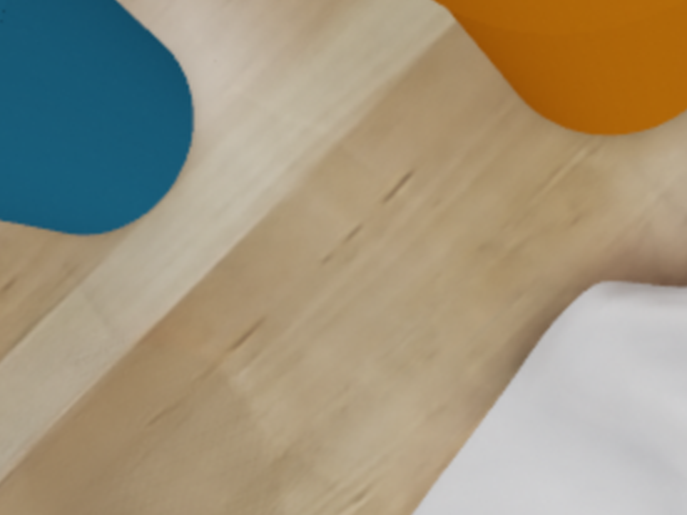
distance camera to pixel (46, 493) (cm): 37.4
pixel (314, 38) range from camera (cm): 37.1
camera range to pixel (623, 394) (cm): 31.3
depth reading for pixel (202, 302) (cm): 36.9
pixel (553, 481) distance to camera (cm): 33.4
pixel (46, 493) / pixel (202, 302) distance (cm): 7.3
